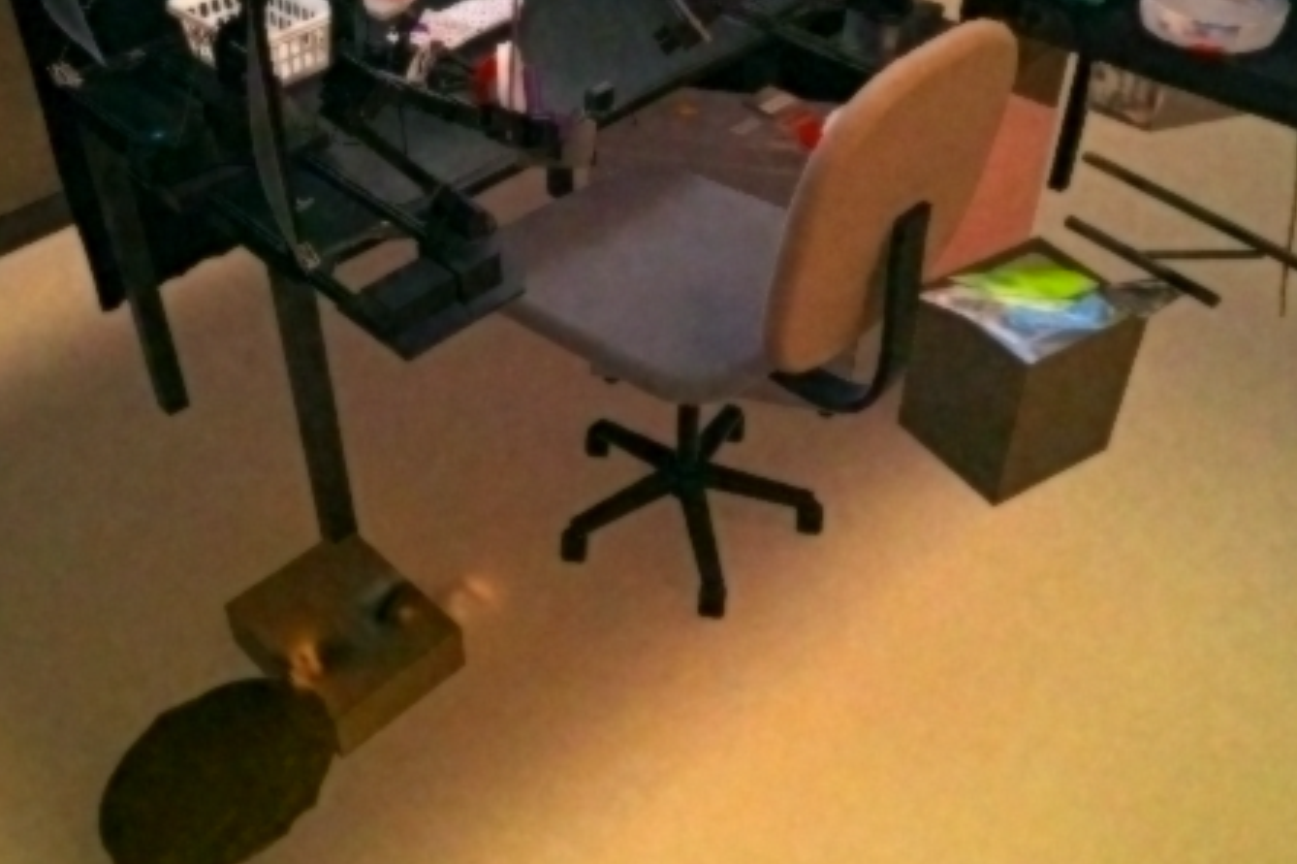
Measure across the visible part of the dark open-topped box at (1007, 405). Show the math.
Actual size ≈ 39.7 cm
Endpoints: (902, 397), (1115, 414)
Size in the image = √((1115 - 902)² + (414 - 397)²) = 214 px
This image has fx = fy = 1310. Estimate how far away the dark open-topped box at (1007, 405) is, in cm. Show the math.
Distance = focal length × actual size / size in the image = 1310 × 39.7 / 214 = 243.0 cm
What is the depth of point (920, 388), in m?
2.539
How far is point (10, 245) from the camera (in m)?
3.196
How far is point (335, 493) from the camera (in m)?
2.239
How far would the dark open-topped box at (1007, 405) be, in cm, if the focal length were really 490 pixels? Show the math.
Distance = focal length × actual size / size in the image = 490 × 39.7 / 214 = 90.9 cm
